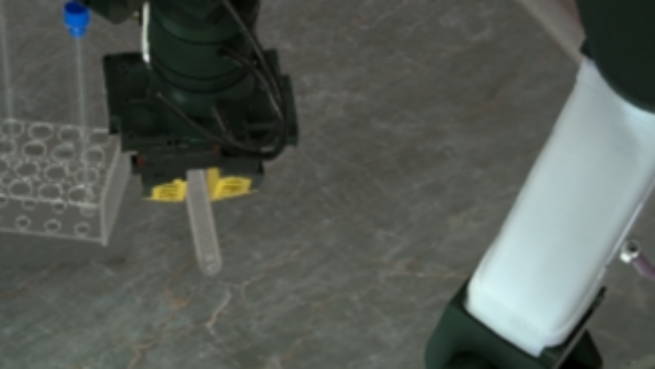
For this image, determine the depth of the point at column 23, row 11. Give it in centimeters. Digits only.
179

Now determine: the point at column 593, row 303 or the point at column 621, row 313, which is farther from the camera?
point at column 621, row 313

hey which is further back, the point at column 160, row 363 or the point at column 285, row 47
point at column 285, row 47

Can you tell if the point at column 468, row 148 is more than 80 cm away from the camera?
yep

